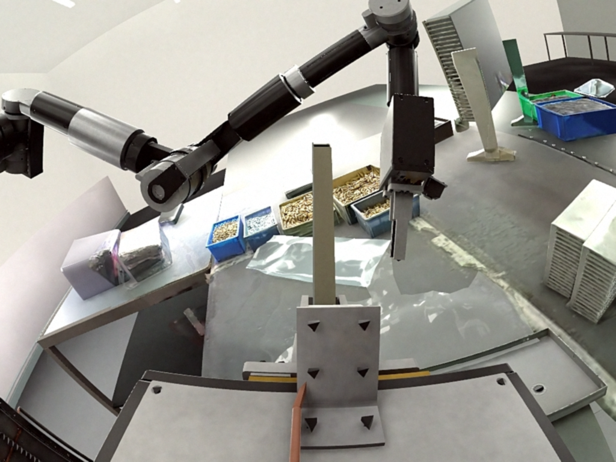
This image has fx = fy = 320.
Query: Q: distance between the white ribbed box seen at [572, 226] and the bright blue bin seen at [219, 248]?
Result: about 0.78 metres
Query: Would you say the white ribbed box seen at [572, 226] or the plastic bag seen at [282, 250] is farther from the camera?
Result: the plastic bag
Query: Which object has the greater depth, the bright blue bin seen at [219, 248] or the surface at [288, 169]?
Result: the surface at [288, 169]
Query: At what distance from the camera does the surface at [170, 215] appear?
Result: about 1.33 metres
